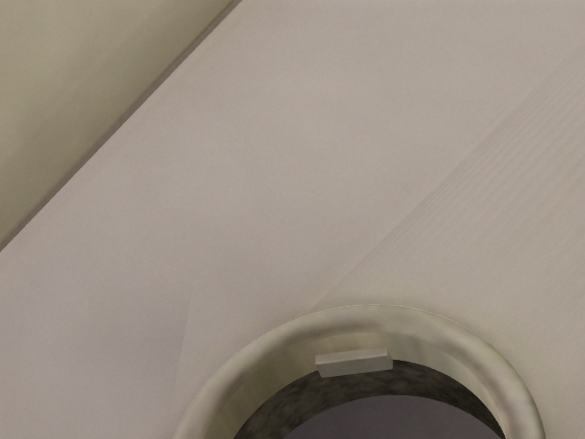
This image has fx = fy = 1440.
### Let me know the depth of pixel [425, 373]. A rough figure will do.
Somewhere near 11 inches.

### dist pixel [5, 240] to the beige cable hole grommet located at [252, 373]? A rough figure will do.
Looks like 3 inches.

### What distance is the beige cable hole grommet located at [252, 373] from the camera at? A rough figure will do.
11 inches from the camera.

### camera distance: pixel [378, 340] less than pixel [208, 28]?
Yep.

